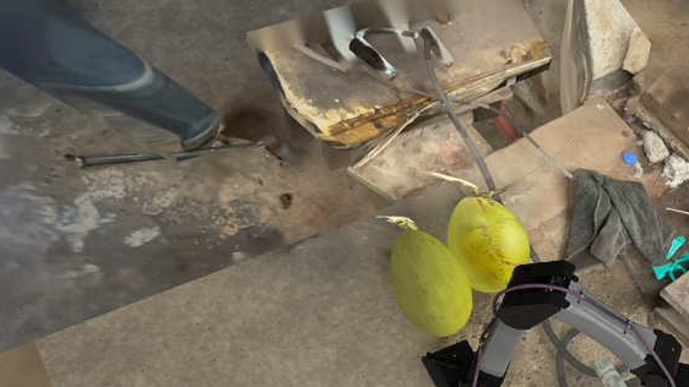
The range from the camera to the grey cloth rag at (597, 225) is 3.00 m.
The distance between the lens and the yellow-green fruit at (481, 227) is 2.88 m.
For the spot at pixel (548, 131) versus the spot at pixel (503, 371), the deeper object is the spot at pixel (548, 131).
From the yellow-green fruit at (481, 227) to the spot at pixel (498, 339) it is 0.40 m.
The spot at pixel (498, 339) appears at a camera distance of 2.52 m.
